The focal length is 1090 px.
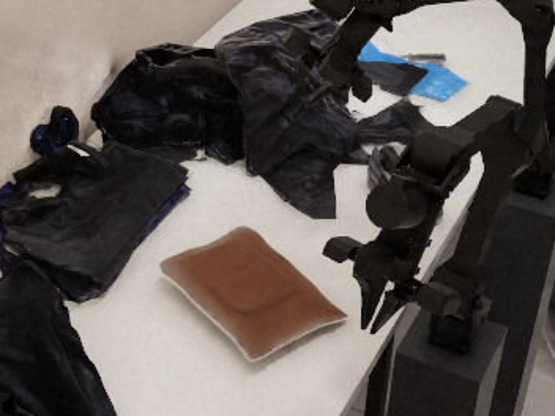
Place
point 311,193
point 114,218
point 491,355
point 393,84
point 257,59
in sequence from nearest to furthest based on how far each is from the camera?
point 491,355 < point 114,218 < point 311,193 < point 257,59 < point 393,84

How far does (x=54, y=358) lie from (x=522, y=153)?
0.76 metres

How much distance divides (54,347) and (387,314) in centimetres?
53.5

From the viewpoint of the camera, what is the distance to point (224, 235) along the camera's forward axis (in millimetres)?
1915

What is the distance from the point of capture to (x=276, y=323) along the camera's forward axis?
1749mm

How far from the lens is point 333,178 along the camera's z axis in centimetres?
211.7

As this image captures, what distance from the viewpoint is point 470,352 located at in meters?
1.77

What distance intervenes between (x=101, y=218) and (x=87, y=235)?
1.84 inches

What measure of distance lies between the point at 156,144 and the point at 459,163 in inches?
34.10

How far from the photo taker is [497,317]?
224.5cm

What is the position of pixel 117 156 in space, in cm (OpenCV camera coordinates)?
(-30.2, -9.7, 205.0)

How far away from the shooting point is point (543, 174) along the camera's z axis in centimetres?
203.9

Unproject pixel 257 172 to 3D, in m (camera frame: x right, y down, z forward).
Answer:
(-0.038, -0.069, 2.110)

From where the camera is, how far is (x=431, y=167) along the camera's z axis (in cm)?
140.5

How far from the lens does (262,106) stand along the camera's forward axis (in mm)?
2113

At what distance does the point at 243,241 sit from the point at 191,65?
493 mm

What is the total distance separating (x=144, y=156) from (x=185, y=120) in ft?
0.41

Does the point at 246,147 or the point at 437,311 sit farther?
the point at 246,147

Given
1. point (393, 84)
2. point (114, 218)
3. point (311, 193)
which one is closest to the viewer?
point (114, 218)

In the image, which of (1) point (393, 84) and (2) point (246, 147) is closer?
(2) point (246, 147)

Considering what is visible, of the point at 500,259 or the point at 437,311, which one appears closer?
the point at 437,311

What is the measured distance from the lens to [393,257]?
1395 mm

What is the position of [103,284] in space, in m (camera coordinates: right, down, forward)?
(-0.292, 0.129, 1.823)
